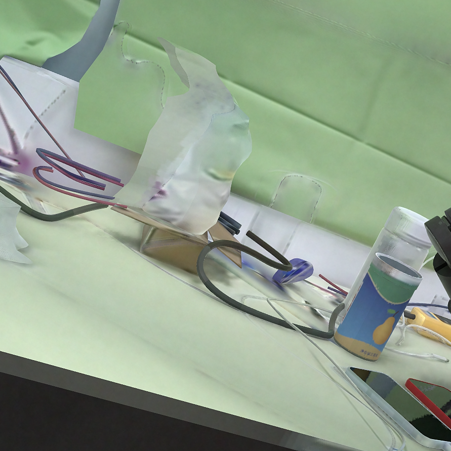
I need the length of the colourful can at (386, 303). Answer in m. No need to be exact. Reply in plain English.
In the real world, the longest dimension of the colourful can at (386, 303) is about 0.1 metres.
Is the colourful can at (386, 303) more than 0.09 metres wide, edge to edge?
No
Find the depth of the white cased phone at (429, 434). Answer in m. No need to be exact. Reply in plain English.
The scene depth at the white cased phone at (429, 434) is 1.1 metres.
